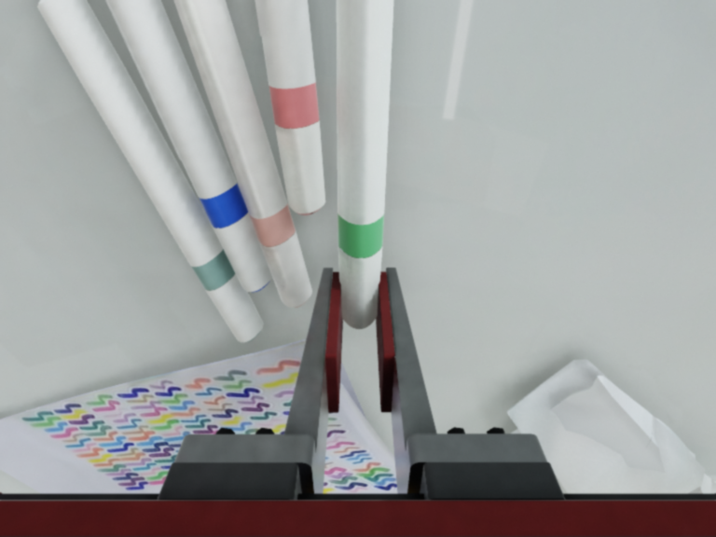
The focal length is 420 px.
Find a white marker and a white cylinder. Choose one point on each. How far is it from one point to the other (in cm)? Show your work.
White marker: pixel (371, 63), depth ~ 9.8 cm
White cylinder: pixel (245, 311), depth ~ 16.9 cm
Offset across the image ~ 8.1 cm
Depth offset = 16.9 - 9.8 = 7.1 cm
Distance = sqrt(offset across the image**2 + depth offset**2) = sqrt(8.1**2 + 7.1**2) = 10.8 cm
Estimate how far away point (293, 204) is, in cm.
14.2
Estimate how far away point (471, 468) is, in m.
0.076
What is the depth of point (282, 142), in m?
0.131
